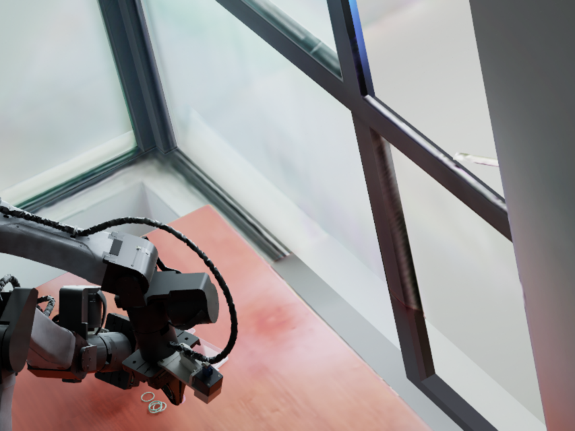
Input: How far away from the viewer does the spot at (x=139, y=351) sit? (Unit: metres) Roughly is fine. Reply in plain English.
Output: Along the camera's viewing axis, the spot at (x=139, y=351) is 4.0 m out.
Input: How far away from the viewer does the spot at (x=124, y=357) sit? (Unit: metres) Roughly is fine. Reply in plain English.
Output: Along the camera's viewing axis, the spot at (x=124, y=357) is 4.1 m out.
Input: How far away from the viewer does the spot at (x=68, y=375) sit? (Unit: metres) Roughly is fine. Reply in plain English.
Output: Along the camera's viewing axis, the spot at (x=68, y=375) is 3.9 m out.
Input: How far away from the viewer does the spot at (x=33, y=351) sit? (Unit: metres) Roughly is fine. Reply in plain English.
Output: Along the camera's viewing axis, the spot at (x=33, y=351) is 3.8 m out.
Input: How far away from the viewer does the spot at (x=39, y=250) sit? (Unit: metres) Roughly is fine. Reply in plain English.
Output: Along the camera's viewing axis, the spot at (x=39, y=250) is 3.9 m out.
